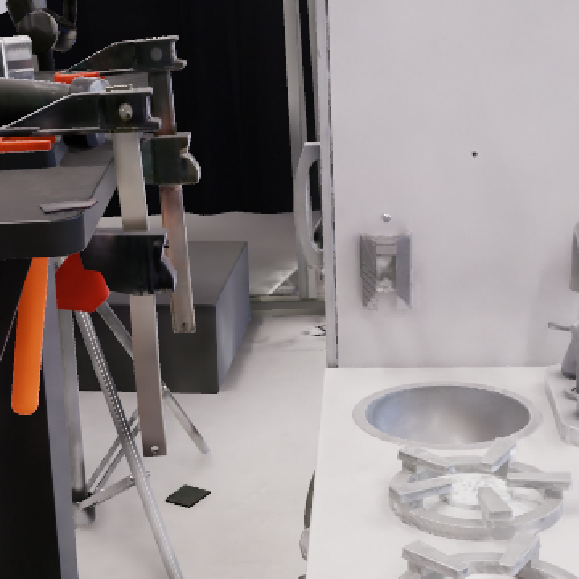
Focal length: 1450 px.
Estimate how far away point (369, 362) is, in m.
1.425
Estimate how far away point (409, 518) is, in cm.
109.0
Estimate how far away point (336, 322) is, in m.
1.425
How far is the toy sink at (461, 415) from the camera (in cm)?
125.3
